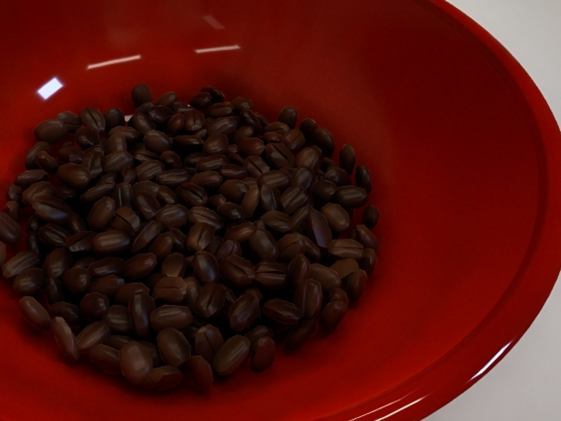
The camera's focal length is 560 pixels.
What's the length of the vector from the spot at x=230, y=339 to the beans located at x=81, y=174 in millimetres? That's roughly 62 millimeters.
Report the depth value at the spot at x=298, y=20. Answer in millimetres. 180 millimeters, roughly.
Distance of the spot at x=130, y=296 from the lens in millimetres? The depth is 127 millimeters.
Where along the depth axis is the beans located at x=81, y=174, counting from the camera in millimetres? It's roughly 148 millimeters from the lens.
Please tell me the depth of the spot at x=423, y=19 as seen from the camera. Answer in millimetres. 158 millimeters from the camera.
